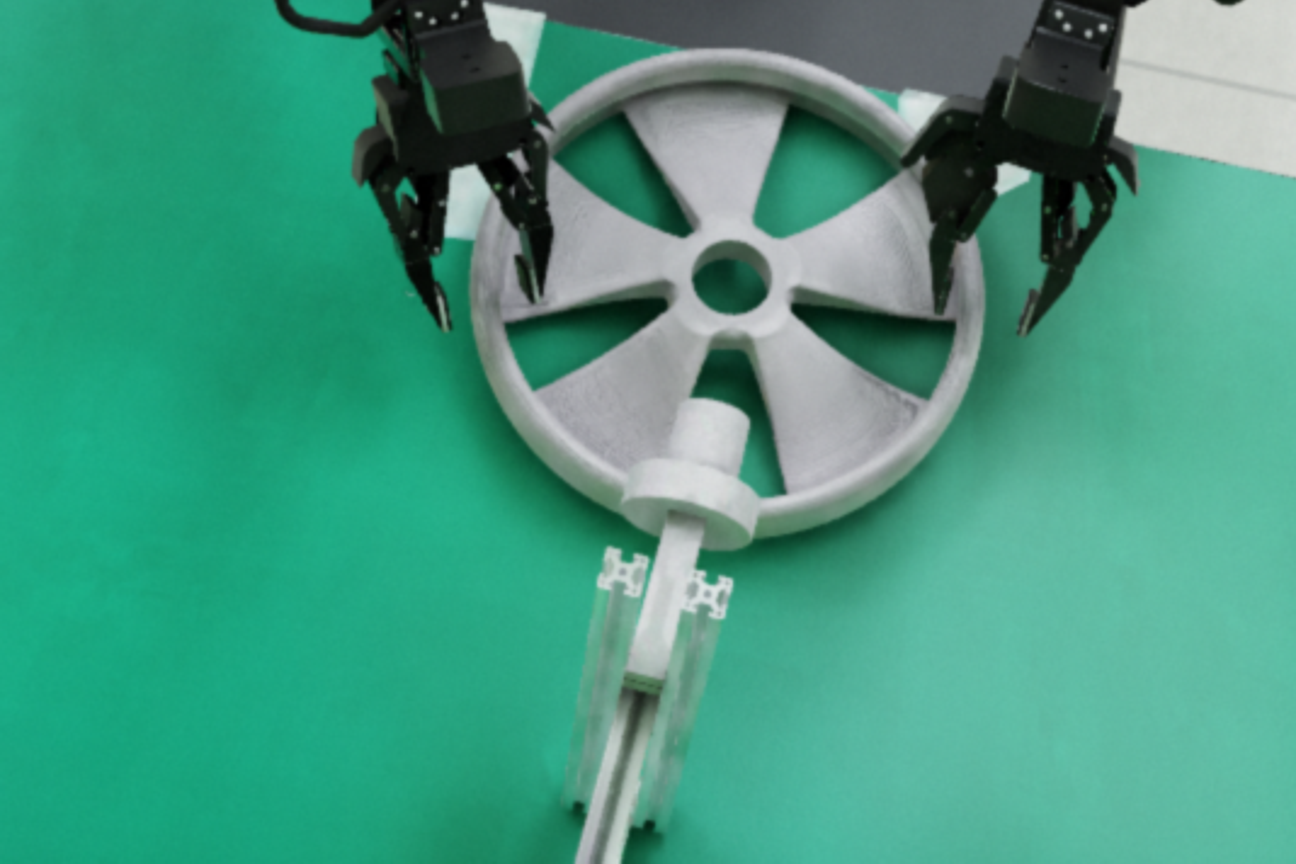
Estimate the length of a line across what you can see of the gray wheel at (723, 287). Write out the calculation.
Actual size ~ 29.2 cm
Opposite edges: (473, 242), (980, 334)
Size in pixels = sqrt((980 - 473)**2 + (334 - 242)**2) = 515 px
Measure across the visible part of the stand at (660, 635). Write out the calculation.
Actual size ~ 5.9 cm
Opposite edges: (592, 616), (713, 651)
Size in pixels = sqrt((713 - 592)**2 + (651 - 616)**2) = 126 px
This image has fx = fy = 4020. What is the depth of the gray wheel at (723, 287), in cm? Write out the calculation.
Depth = focal length * actual size / size in pixels = 4020 * 29.2 / 515 = 227.9 cm
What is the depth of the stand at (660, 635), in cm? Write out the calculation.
Depth = focal length * actual size / size in pixels = 4020 * 5.9 / 126 = 188.2 cm
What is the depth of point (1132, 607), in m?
2.292
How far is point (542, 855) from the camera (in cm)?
219.6
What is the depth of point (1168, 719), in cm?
227.2
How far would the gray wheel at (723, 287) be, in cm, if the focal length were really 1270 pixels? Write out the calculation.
Depth = focal length * actual size / size in pixels = 1270 * 29.2 / 515 = 72.0 cm
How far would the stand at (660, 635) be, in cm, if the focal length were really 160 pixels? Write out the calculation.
Depth = focal length * actual size / size in pixels = 160 * 5.9 / 126 = 7.5 cm
